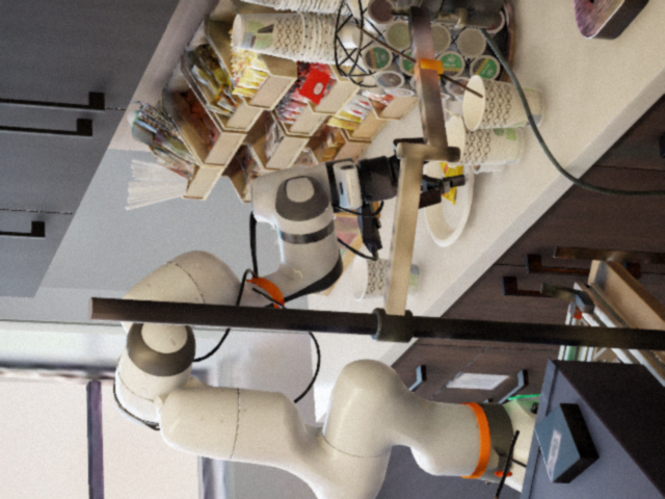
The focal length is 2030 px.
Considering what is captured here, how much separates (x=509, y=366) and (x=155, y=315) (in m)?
1.59

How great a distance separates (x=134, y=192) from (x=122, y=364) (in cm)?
120.6

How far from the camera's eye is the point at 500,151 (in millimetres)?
3319

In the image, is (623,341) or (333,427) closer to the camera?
(623,341)

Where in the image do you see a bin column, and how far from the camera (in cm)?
[223,153], 408.4 cm

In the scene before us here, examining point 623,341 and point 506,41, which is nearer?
point 623,341

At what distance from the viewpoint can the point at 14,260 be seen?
404.5cm

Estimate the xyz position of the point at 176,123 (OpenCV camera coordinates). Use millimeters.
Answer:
(-318, -257, 4136)

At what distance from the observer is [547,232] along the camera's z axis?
345.8 centimetres

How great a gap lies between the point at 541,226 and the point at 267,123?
2.981 feet

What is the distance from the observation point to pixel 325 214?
328.4 centimetres

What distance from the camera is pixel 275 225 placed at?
3311 millimetres

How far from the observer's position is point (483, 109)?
321.4 cm

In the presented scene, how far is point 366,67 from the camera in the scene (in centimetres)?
333.7

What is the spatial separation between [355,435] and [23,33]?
0.82 meters

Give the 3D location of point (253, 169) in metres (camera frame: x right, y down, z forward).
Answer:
(-0.165, -0.165, 4.227)

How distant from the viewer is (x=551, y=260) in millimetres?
3582

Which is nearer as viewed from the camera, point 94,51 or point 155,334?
point 155,334
